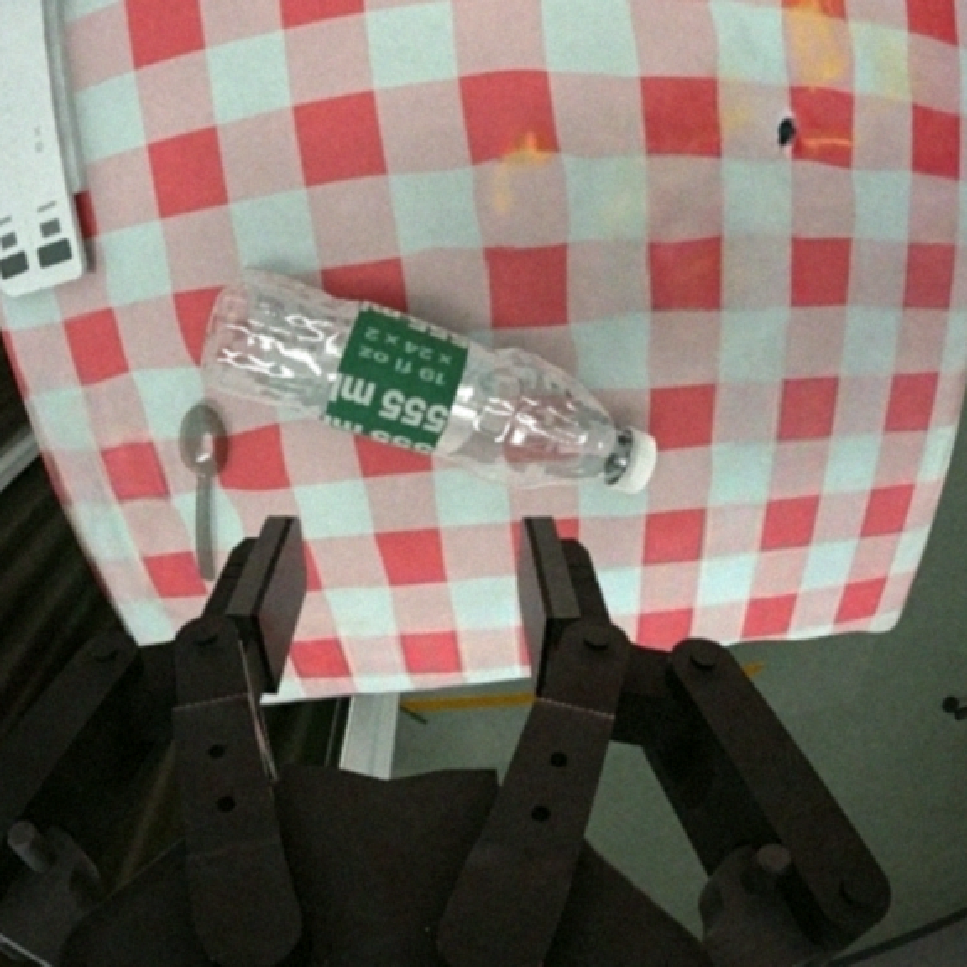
Prompt: Which way, and how far, should the hand shift sideways to be centered on the clear plastic bottle at (x=358, y=388)?
(A) left 2.7 centimeters (B) right 2.7 centimeters
Response: A

Prompt: side-to-side offset of the transparent spoon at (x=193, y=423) from fingertips
(A) right 13.0 centimeters (B) left 13.0 centimeters
Response: B

Prompt: Operator check: the long flat white bar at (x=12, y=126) left or right of TCP?
(A) left (B) right
Response: A

